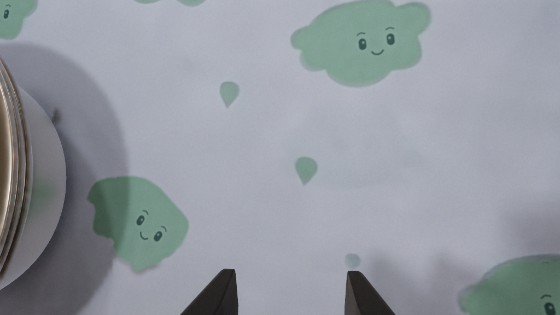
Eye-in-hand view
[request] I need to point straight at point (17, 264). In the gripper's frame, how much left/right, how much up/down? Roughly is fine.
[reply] 14 cm to the left, 8 cm down
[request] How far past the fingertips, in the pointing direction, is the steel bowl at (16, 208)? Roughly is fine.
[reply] 8 cm
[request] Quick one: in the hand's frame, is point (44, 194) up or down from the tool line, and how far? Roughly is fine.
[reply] 5 cm down
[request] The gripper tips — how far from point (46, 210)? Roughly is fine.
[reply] 18 cm
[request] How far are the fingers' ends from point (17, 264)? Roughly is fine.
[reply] 19 cm
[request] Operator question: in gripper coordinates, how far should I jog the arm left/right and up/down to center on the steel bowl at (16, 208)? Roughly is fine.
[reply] 12 cm to the left, 3 cm down
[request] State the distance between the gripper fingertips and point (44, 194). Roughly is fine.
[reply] 18 cm
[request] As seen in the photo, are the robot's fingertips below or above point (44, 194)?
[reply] below
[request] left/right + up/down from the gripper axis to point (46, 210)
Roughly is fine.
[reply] 13 cm to the left, 6 cm down
